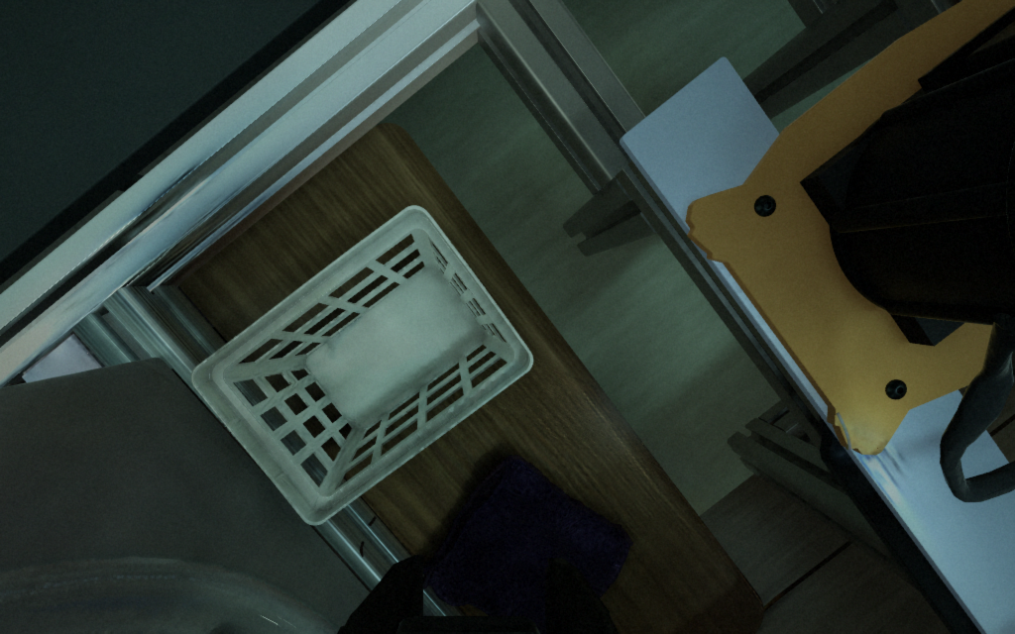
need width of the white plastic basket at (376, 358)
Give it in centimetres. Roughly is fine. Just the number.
11
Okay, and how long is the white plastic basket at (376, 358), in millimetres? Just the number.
149
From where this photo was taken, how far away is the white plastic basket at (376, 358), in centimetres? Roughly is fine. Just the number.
27
